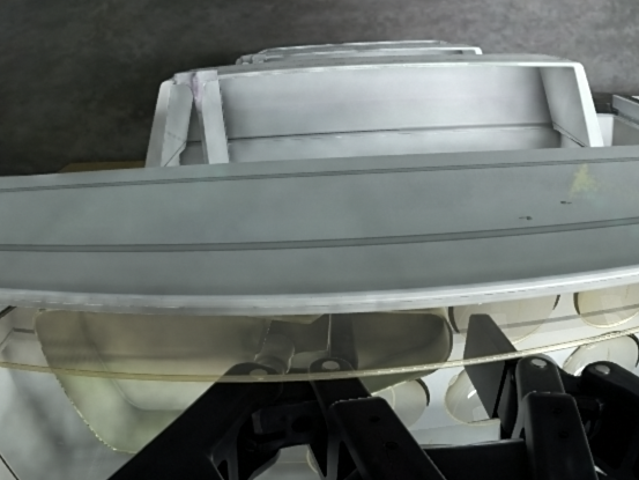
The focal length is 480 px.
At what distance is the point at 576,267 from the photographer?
8.8cm

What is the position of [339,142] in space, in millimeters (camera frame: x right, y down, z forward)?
(21, -102, 496)

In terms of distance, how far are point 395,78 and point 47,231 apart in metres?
0.412

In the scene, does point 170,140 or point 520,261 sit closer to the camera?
point 520,261

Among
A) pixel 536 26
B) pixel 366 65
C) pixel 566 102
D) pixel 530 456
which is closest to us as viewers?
pixel 530 456

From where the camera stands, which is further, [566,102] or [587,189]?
[566,102]

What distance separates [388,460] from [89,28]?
1517 mm

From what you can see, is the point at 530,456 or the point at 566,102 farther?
the point at 566,102

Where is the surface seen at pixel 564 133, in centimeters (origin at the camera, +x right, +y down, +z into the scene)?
(26.2, -10.8, 45.5)

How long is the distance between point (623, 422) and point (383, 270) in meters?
0.088

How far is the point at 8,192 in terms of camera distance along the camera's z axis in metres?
0.155

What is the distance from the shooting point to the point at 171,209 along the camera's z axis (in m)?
0.132

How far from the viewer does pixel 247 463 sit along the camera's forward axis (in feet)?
0.374

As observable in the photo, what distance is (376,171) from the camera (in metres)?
0.149

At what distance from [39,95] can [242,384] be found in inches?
62.78

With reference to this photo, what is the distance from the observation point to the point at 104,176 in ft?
0.537

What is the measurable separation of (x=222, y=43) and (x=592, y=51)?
1124mm

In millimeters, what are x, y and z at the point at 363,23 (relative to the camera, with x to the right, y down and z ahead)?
(121, -596, 1224)

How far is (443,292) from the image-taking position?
8.7 centimetres

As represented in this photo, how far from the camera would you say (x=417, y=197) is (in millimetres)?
129

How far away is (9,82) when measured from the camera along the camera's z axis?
1313mm

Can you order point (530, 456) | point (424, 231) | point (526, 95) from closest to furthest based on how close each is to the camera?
point (530, 456) < point (424, 231) < point (526, 95)

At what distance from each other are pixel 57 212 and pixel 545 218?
141 millimetres
